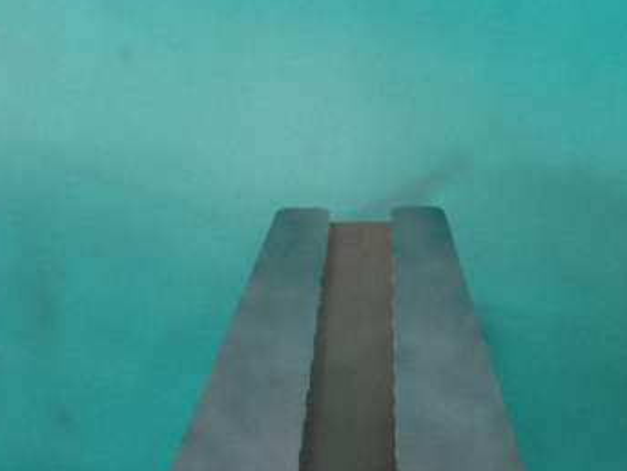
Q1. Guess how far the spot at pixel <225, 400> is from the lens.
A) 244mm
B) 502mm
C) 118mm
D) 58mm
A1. D)

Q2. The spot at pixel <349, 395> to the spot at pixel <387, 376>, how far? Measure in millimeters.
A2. 3mm

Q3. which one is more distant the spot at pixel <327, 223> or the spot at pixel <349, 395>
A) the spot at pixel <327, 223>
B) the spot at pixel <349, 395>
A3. A)

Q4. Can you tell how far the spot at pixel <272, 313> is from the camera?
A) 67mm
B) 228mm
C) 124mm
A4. A)

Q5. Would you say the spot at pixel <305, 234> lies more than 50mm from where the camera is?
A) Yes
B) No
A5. A)

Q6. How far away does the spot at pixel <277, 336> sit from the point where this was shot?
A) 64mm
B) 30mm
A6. A)

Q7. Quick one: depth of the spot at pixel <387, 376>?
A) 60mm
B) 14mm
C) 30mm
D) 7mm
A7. A)

